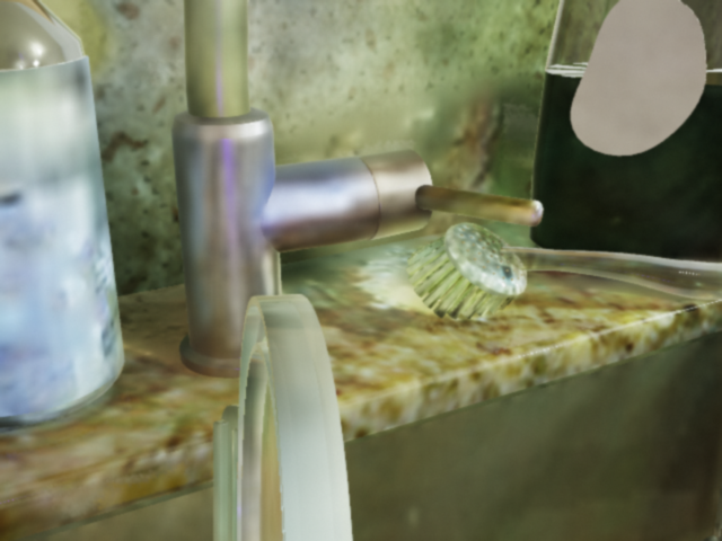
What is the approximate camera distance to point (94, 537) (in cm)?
31.2

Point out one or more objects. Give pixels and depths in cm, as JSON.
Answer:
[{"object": "dish brush", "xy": [492, 282], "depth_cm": 41.5}, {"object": "tap lever", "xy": [466, 207], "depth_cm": 37.2}]

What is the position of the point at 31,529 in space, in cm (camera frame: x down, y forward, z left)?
(9.0, 30.3, 11.5)

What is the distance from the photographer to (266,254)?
1.189 feet

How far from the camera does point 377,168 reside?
37.9 centimetres

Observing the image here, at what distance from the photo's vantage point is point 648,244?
0.468m

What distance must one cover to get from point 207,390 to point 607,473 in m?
0.209

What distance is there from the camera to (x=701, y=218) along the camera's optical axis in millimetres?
454

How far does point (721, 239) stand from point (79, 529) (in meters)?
0.343

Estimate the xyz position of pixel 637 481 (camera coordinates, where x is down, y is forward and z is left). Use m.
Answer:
(0.109, 0.449, -0.143)

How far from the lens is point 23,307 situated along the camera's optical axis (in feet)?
1.023

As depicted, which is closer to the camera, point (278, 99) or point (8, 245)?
point (8, 245)

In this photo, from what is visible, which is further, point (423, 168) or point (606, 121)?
point (606, 121)

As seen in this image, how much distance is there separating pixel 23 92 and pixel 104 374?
11.5 centimetres

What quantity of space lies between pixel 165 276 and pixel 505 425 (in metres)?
0.193

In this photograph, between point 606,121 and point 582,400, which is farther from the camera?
point 606,121

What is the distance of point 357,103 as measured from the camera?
1.583 feet

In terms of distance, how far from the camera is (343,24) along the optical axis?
46.3 centimetres
